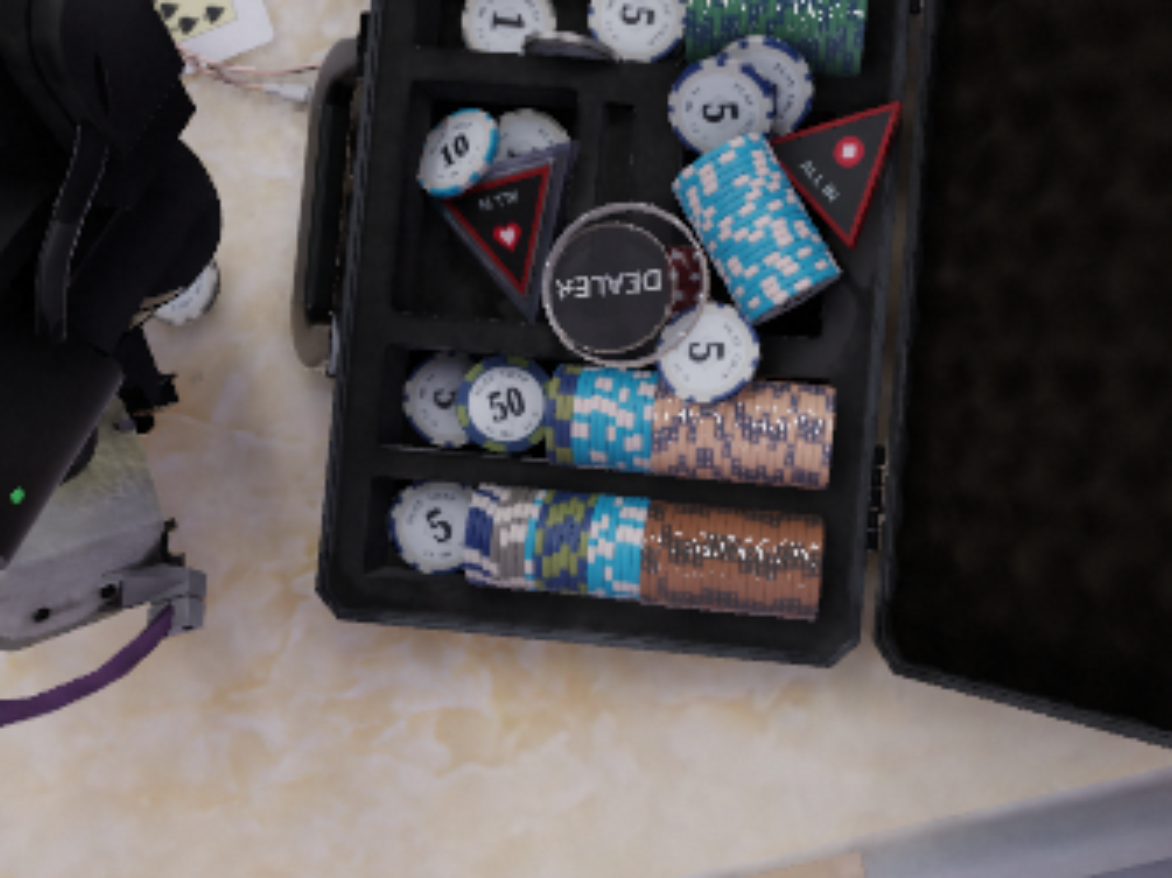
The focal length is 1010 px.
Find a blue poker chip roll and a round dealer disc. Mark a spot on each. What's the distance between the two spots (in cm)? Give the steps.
Blue poker chip roll: pixel (795, 260), depth ~ 36.0 cm
Round dealer disc: pixel (596, 274), depth ~ 38.2 cm
Difference across the image ~ 7.4 cm
Depth difference = 38.2 - 36.0 = 2.2 cm
Distance = sqrt(difference across the image**2 + depth difference**2) = sqrt(7.4**2 + 2.2**2) = 7.7 cm
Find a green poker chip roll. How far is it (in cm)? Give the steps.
Pixel: (841, 8)
Opposite edges: (686, 14), (863, 26)
Size in pixels = sqrt((863 - 686)**2 + (26 - 14)**2) = 177 px
Actual size ~ 6.6 cm
Distance = focal length * actual size / size in pixels = 1010 * 6.6 / 177 = 37.7 cm
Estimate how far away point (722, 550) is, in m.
0.371
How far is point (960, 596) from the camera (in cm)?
36.2
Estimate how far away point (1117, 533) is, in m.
0.328
